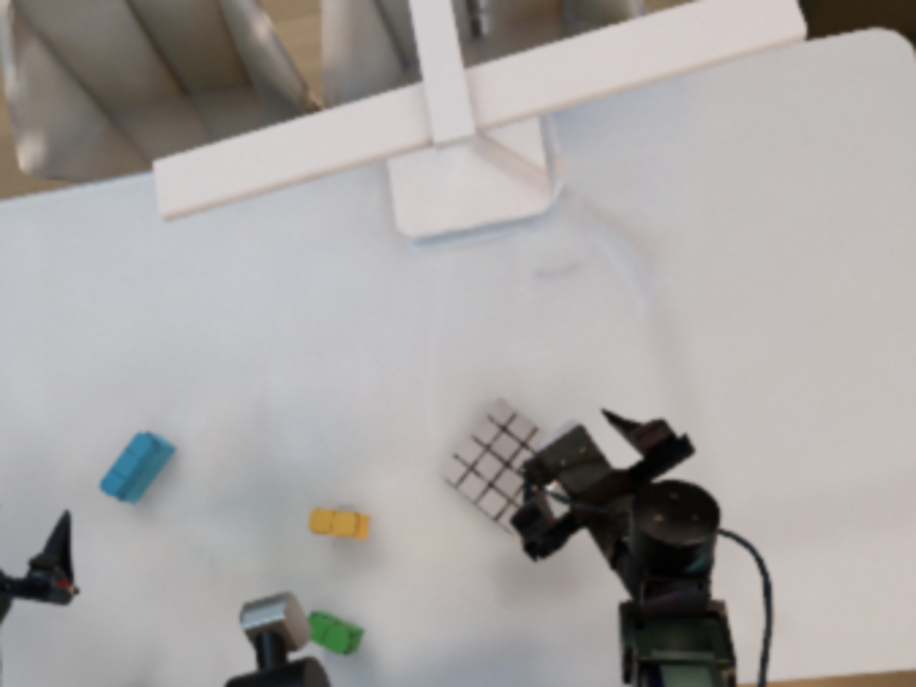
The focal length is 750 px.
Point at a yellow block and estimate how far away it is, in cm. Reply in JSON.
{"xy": [355, 527], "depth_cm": 91.5}
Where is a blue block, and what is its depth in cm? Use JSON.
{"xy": [143, 451], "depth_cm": 97.9}
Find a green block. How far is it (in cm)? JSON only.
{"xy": [350, 633], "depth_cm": 89.6}
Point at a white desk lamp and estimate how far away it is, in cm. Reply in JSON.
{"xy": [475, 159], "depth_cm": 102.4}
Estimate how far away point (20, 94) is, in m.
1.121
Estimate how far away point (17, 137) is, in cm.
112.5
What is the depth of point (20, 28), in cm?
111.4
